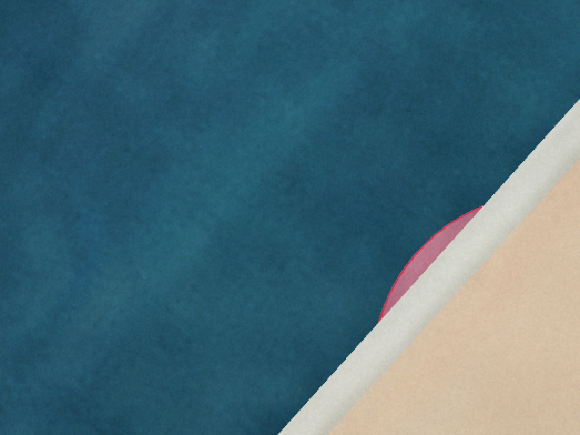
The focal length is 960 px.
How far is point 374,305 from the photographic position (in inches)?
11.74

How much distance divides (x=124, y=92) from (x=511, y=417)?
174mm

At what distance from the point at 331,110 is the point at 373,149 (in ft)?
0.06

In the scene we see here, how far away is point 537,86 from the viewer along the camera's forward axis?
30.9cm

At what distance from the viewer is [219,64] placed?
0.33 meters

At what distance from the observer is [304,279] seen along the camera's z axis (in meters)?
0.30

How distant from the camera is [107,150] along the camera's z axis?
12.82 inches

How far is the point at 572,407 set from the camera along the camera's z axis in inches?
8.92

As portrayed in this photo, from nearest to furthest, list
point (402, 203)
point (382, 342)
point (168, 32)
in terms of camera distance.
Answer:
1. point (382, 342)
2. point (402, 203)
3. point (168, 32)

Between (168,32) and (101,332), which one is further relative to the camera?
(168,32)

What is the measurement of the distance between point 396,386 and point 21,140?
0.540 ft

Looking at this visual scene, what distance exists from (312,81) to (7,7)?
11.1 cm

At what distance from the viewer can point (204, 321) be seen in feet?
1.00

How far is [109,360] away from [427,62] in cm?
14.0

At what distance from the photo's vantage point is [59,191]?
324 millimetres

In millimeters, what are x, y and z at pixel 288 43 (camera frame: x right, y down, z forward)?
(0, -58, 326)

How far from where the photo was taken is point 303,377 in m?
0.30

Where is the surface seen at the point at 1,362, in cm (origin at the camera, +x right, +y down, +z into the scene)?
(-9.1, 4.6, 31.2)

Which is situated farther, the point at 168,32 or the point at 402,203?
the point at 168,32

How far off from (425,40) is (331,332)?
10.2cm

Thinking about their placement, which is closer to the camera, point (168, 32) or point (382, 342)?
point (382, 342)

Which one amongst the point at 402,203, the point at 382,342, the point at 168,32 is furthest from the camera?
the point at 168,32

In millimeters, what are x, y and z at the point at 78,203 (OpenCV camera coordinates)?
(-69, -4, 322)
